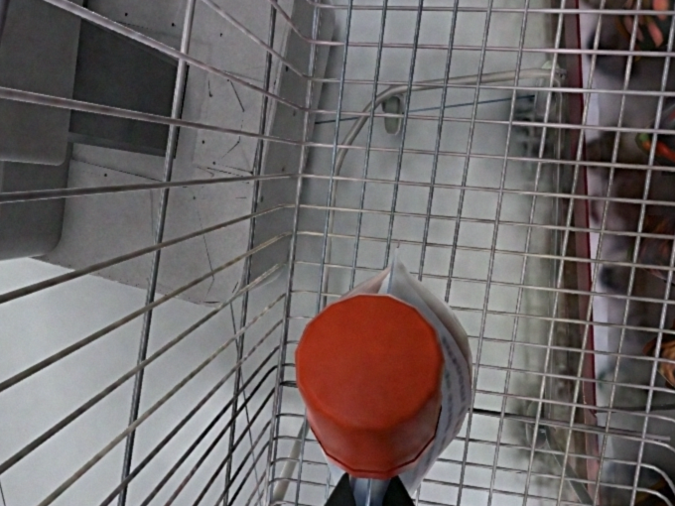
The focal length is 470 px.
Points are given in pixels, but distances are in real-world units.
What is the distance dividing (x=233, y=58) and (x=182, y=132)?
0.389ft

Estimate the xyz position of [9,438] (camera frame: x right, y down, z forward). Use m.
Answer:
(-0.718, 0.410, 1.072)

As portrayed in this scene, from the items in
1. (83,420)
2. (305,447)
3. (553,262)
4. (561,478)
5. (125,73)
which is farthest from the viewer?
(83,420)

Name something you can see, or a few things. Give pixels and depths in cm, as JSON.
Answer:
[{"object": "wire shopping cart", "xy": [392, 106], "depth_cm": 74.6}]

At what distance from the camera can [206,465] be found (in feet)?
3.217

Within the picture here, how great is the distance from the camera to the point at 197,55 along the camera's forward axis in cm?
63.5

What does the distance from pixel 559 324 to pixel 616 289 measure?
0.180 m

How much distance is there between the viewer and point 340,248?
0.870 meters

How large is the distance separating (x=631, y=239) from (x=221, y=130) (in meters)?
0.606

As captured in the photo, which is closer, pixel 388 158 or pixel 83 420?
pixel 388 158

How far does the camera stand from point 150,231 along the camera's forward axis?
0.674 metres

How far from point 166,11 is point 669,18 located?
0.595m

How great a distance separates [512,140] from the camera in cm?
78.8

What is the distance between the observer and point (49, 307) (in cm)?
101.2

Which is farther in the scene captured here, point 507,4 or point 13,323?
point 13,323

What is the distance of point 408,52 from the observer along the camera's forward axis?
0.808 m

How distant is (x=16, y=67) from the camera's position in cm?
38.6

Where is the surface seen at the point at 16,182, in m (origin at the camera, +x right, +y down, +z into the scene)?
(-0.391, -0.086, 0.612)
